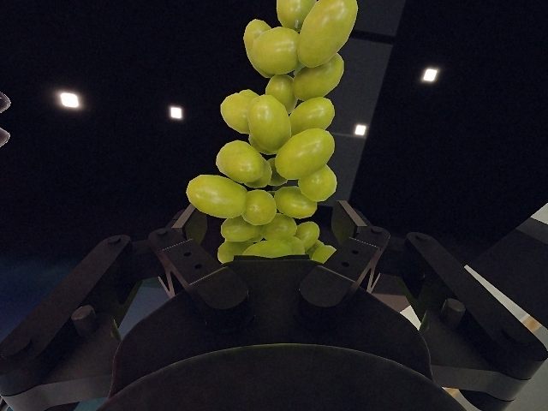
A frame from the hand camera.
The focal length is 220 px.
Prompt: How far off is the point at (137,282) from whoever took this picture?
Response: 4 inches

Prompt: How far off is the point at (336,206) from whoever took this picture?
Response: 6 inches

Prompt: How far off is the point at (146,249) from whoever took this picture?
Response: 4 inches

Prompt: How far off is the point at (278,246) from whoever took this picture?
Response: 5 inches

